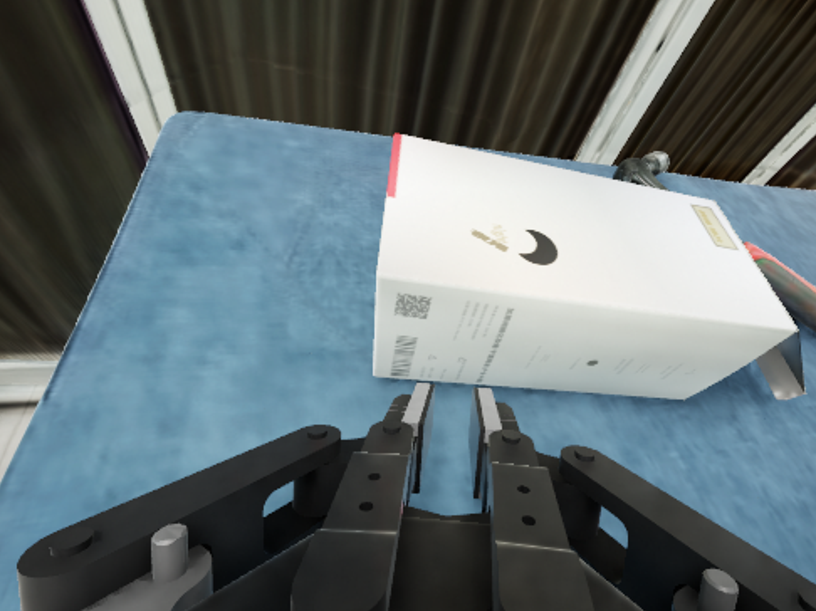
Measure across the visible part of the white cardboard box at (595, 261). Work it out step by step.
Actual size ≈ 12.3 cm
Endpoints: (586, 392), (602, 178)
Size in the image = √((602 - 586)² + (392 - 178)²) = 215 px
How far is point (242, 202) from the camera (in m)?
0.268
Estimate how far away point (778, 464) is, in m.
0.248
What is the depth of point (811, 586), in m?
0.067
